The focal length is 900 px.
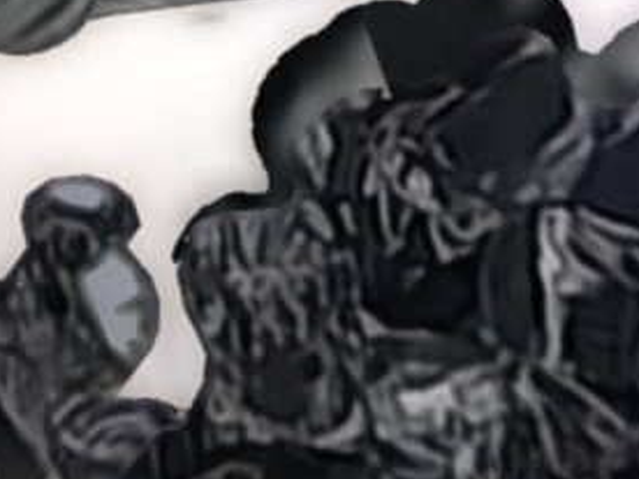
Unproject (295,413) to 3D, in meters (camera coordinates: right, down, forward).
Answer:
(-0.006, 0.038, 0.207)

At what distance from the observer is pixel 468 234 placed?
0.647 ft

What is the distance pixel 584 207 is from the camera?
0.653ft

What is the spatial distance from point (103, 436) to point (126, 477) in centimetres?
1.2

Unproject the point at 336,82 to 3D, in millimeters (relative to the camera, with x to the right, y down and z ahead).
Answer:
(4, -35, 197)

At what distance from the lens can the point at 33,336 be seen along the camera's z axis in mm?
204

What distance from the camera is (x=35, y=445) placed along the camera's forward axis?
20.6 cm

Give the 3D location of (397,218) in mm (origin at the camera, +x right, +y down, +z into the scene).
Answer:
(16, -5, 200)

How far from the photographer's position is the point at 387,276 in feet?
0.658

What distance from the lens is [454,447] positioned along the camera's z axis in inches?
8.07

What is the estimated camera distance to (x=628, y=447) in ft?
0.675

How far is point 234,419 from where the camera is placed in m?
0.209

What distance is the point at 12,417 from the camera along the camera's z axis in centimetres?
20.4
